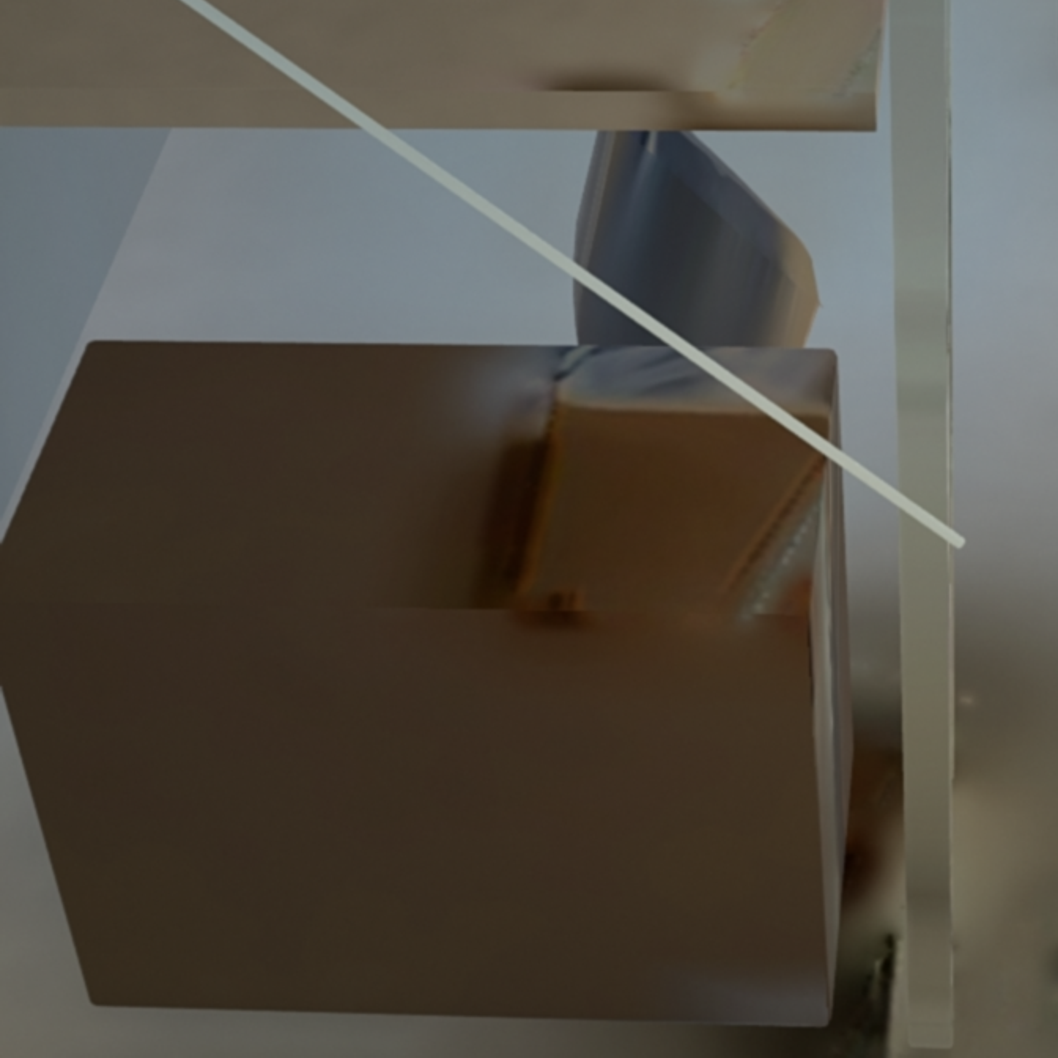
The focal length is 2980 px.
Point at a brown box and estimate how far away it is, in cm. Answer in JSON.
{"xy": [539, 577], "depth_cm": 120.3}
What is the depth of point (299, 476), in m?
1.260
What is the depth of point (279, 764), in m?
1.252
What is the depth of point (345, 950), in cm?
132.3
